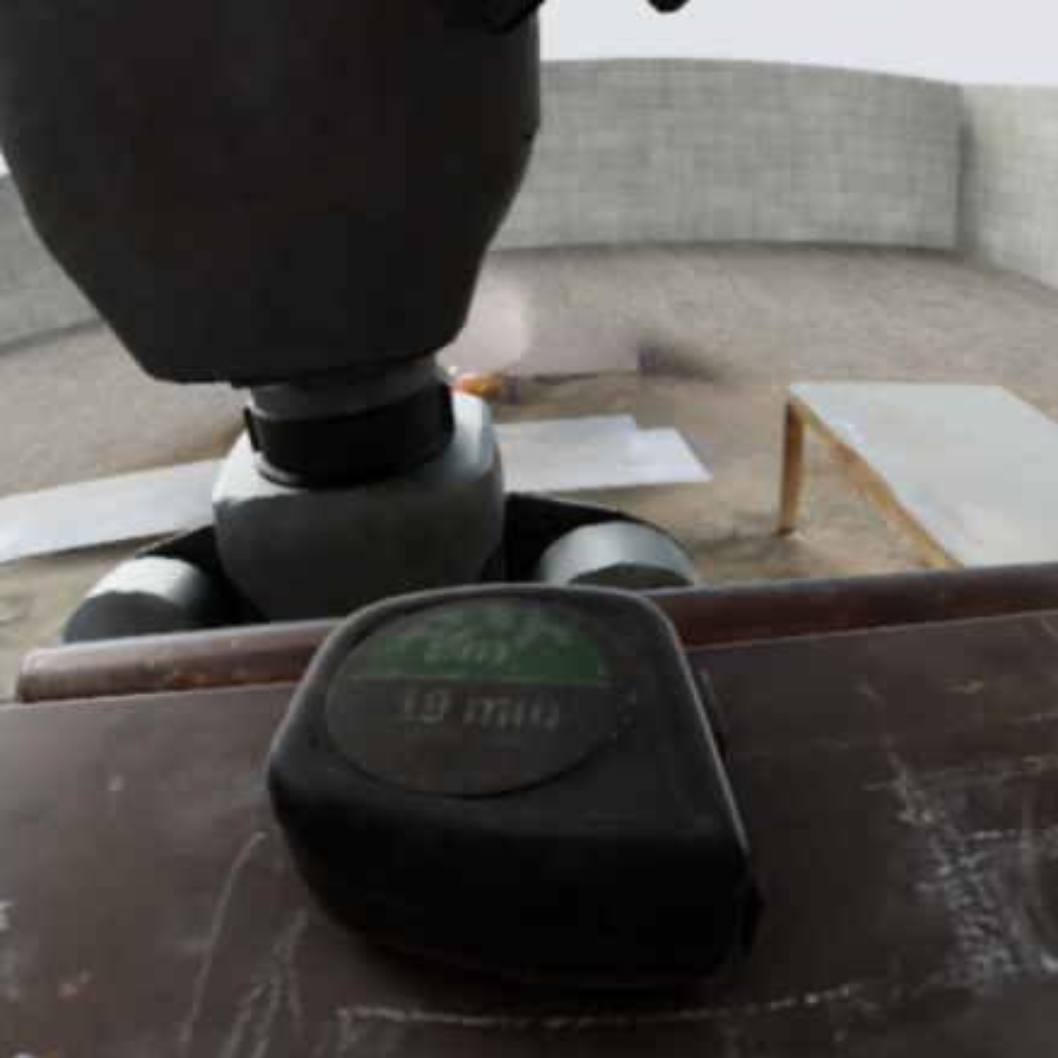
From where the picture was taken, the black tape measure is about 12.4 centimeters away.
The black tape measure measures 7.0 centimeters across.
